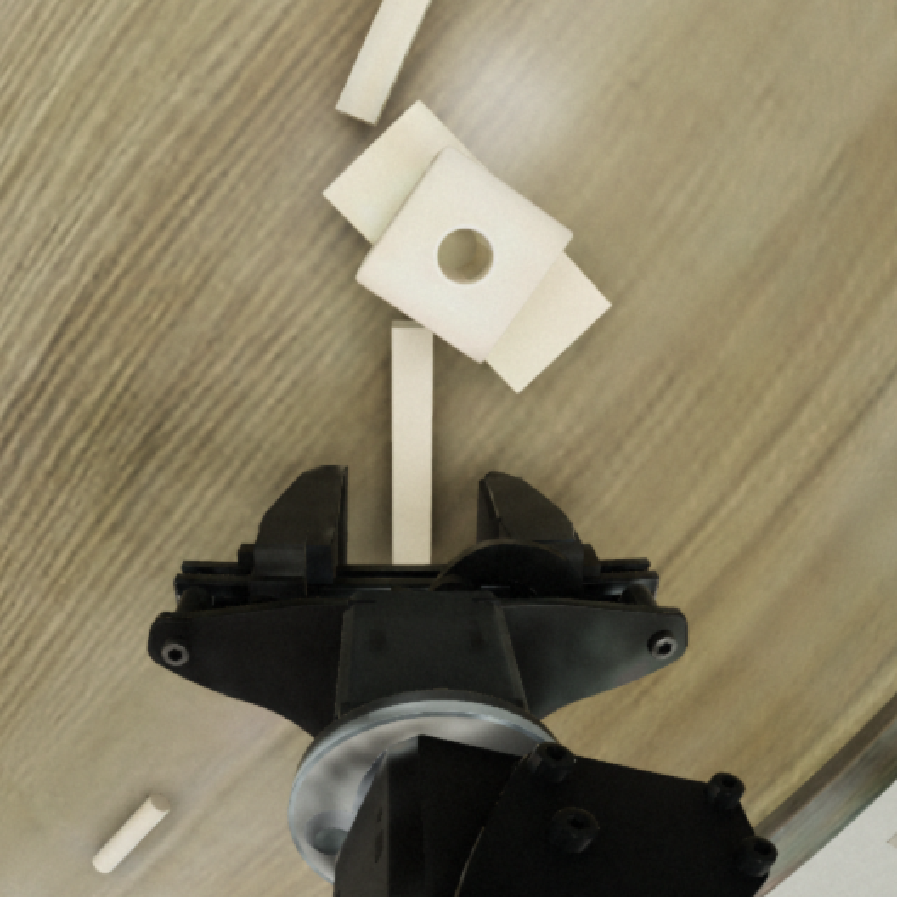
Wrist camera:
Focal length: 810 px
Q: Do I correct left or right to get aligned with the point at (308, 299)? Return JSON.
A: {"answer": "left"}
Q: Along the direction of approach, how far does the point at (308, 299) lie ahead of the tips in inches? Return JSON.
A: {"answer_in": 0.6}
